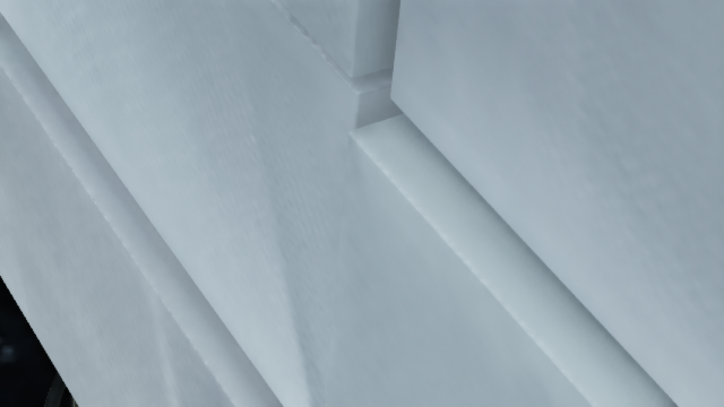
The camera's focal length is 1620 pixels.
From the camera, how far is the spot at (3, 20)?
Answer:
0.645 metres
From the camera, how far is the spot at (651, 218)?
Answer:
0.308 metres
From the camera, how far is the spot at (712, 214)?
Answer:
0.291 metres
From the camera, how far is the spot at (704, 318)?
Answer:
0.303 metres
From the camera, how far is the spot at (50, 32)?
Answer:
0.593 metres
